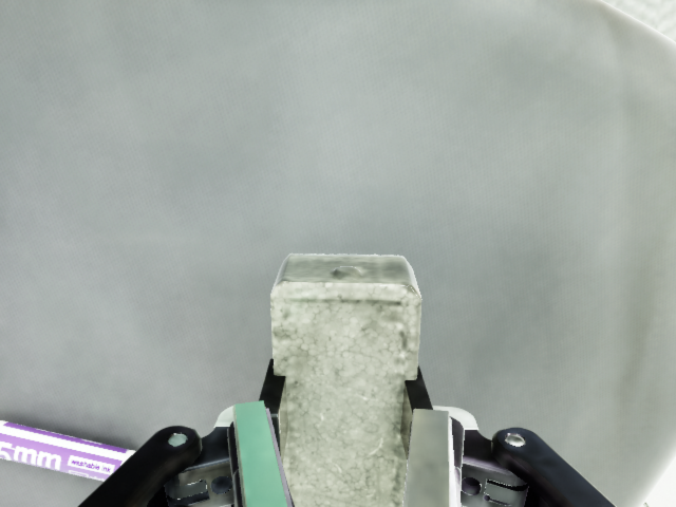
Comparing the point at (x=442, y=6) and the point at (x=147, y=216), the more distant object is the point at (x=147, y=216).
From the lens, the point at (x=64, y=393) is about 0.270 meters away.
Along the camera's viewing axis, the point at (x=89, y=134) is 0.225 meters out.
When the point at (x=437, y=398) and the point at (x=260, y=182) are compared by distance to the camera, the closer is the point at (x=260, y=182).
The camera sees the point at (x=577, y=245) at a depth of 0.247 meters.
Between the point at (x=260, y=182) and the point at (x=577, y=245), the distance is 0.157 meters.
